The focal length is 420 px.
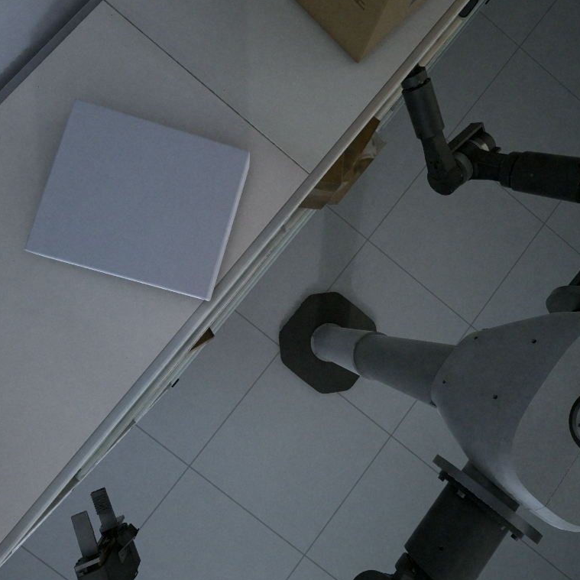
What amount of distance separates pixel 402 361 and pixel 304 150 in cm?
68.1

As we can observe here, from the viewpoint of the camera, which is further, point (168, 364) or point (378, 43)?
point (168, 364)

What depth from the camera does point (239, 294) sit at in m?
1.42

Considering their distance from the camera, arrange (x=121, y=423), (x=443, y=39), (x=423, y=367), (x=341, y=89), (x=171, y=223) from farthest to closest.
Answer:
(x=443, y=39) → (x=423, y=367) → (x=121, y=423) → (x=341, y=89) → (x=171, y=223)

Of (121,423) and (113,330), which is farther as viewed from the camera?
(121,423)

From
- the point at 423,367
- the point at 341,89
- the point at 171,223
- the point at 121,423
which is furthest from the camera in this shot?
the point at 423,367

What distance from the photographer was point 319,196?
2.812 ft

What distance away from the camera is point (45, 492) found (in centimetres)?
54.0

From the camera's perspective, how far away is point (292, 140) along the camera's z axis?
60.5cm

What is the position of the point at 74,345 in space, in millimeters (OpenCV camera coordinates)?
(-286, 74, 554)

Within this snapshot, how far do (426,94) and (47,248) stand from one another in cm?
73.3

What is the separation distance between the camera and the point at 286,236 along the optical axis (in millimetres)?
1446

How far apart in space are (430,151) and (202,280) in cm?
63.9

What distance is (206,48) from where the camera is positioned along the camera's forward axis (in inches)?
23.55

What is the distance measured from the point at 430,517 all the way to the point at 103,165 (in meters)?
0.69

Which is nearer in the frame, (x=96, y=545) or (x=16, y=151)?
(x=16, y=151)

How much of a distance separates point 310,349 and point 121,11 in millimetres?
1911

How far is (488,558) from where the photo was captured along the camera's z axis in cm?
61.5

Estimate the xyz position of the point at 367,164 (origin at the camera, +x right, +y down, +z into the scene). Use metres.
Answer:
(0.255, -0.414, 1.381)

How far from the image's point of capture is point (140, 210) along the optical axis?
519mm

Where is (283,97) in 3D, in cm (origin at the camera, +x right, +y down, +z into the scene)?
(-0.9, -28.0, 60.8)

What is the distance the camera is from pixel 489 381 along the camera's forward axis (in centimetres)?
66.1

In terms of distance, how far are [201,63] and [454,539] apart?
2.561 ft
